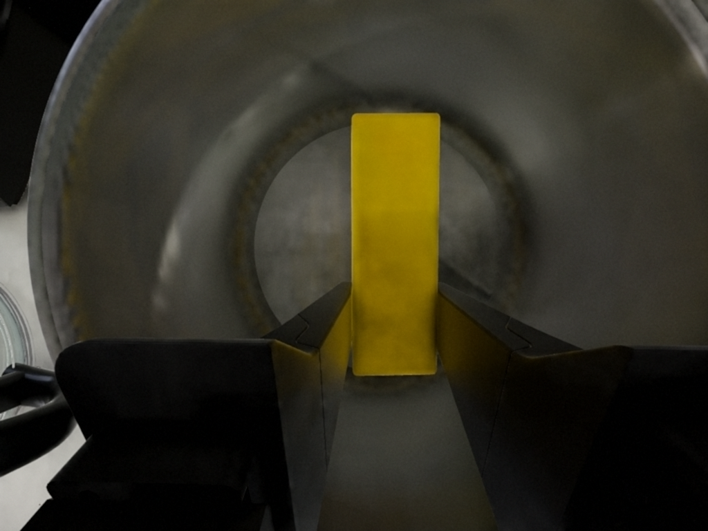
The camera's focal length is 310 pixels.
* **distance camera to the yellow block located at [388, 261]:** 96 mm
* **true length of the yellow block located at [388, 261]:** 81 mm
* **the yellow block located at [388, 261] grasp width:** 27 mm
